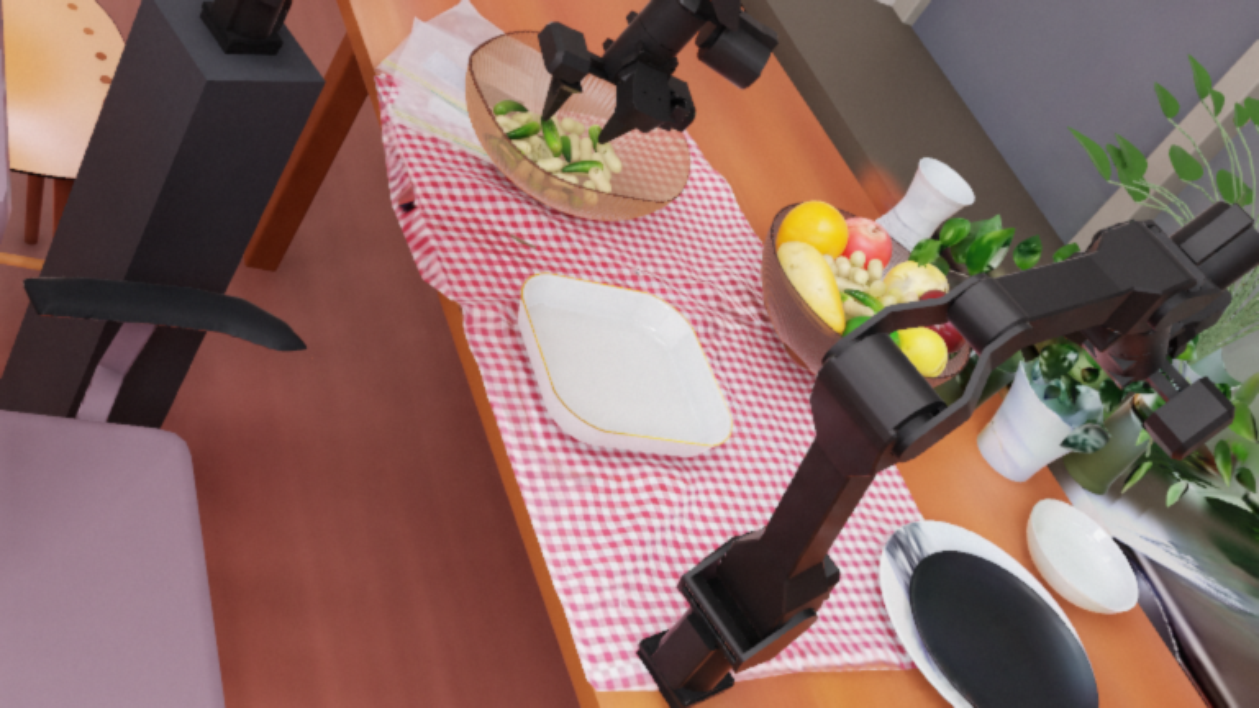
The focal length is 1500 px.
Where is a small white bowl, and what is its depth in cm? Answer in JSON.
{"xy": [1090, 571], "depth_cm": 165.6}
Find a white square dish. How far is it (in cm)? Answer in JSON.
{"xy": [620, 363], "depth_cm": 147.0}
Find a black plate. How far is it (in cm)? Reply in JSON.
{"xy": [987, 644], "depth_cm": 145.3}
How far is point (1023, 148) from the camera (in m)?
2.341
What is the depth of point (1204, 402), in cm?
119.3
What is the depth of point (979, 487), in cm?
167.0
